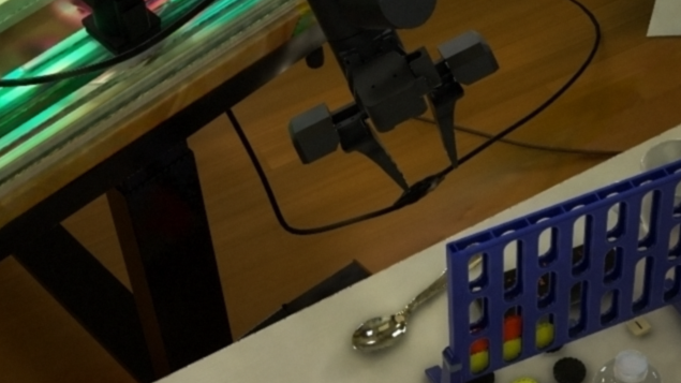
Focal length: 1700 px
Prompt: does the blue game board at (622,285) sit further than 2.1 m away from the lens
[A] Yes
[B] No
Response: B

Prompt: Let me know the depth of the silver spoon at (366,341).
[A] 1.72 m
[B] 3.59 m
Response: A

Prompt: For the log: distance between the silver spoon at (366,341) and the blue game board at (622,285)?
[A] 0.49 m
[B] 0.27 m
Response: B

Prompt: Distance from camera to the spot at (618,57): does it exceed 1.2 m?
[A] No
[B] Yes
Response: B

